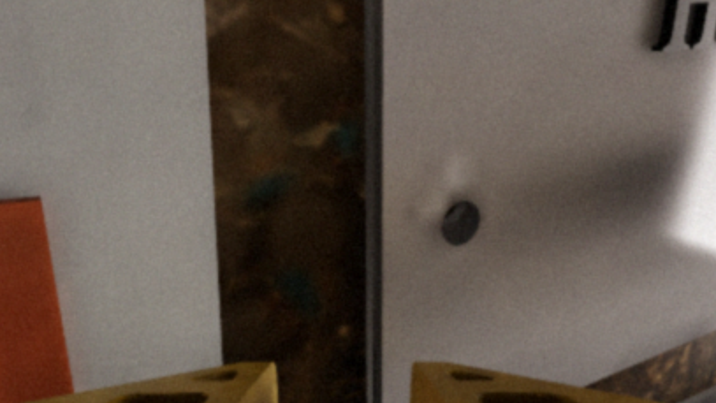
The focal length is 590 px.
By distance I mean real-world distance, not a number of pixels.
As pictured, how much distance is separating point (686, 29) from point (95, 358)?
0.158 m

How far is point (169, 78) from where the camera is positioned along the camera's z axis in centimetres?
10.0

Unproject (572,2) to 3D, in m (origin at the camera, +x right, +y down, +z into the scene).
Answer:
(0.047, -0.043, 0.132)

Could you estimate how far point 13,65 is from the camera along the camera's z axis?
89mm

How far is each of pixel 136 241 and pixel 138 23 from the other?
37mm

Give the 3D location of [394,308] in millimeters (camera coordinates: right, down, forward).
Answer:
(8, 24, 131)

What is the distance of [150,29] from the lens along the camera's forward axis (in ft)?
0.318

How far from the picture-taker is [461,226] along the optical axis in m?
0.143

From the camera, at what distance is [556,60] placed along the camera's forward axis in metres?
0.134

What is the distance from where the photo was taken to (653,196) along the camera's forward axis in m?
0.166

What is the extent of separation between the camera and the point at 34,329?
9.7 centimetres

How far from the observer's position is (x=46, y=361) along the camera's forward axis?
0.100 meters

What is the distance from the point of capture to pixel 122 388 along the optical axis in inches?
2.85

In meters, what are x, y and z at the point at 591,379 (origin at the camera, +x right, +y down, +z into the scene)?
(0.071, 0.055, 0.177)

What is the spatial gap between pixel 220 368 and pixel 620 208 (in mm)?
121
